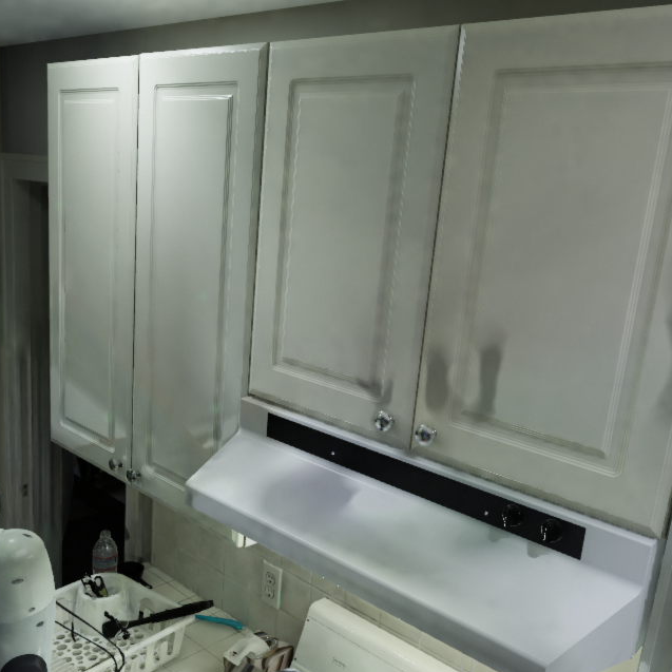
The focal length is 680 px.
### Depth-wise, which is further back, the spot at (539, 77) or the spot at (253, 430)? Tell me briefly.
The spot at (253, 430) is more distant.

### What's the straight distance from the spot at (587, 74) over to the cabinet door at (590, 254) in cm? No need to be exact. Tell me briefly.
Estimated: 21 cm.

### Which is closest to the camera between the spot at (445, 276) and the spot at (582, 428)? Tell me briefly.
The nearer one is the spot at (582, 428).

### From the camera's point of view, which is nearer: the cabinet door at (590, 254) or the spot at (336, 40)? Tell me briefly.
The cabinet door at (590, 254) sits closer.

